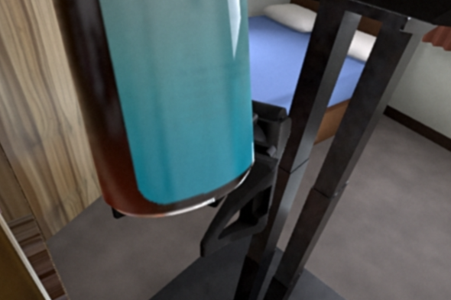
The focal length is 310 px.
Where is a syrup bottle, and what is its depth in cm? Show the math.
Position in the image: (167, 154)
Edge pixels: (69, 69), (248, 25)
Apparent span = sqrt((248 - 69)^2 + (69 - 25)^2) = 184 px
Real span: about 5.3 cm
Distance from the camera = focal length * real span / apparent span = 310 * 5.3 / 184 = 8.9 cm
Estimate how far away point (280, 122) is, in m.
0.311
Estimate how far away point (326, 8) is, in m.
0.446
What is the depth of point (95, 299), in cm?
134.0
